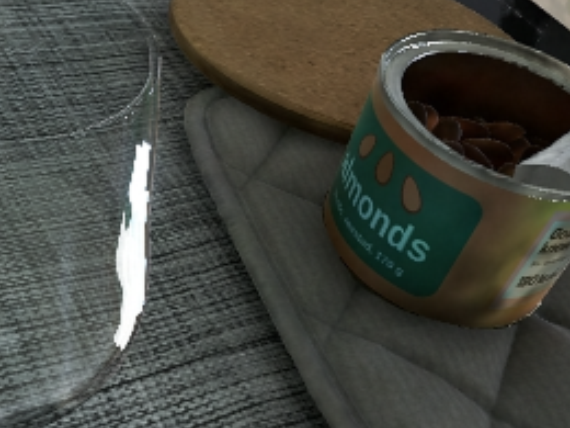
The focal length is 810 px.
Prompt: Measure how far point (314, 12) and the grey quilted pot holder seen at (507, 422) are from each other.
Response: 230 mm.

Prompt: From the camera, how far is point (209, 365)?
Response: 250 mm.

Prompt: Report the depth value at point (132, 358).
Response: 243 mm.

